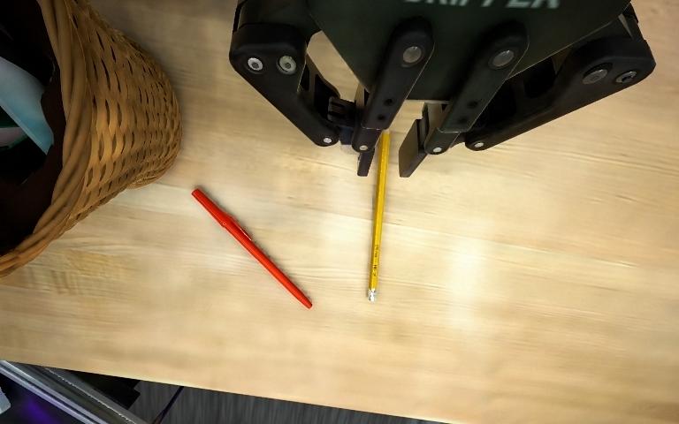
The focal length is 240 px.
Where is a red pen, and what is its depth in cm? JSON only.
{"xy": [280, 276], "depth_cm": 22.6}
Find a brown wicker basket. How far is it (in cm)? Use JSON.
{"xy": [98, 101], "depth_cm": 10.0}
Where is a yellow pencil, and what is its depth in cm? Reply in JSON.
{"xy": [385, 134], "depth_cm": 19.1}
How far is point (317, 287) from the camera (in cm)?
23.8
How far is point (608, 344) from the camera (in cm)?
25.3
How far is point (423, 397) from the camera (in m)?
0.276
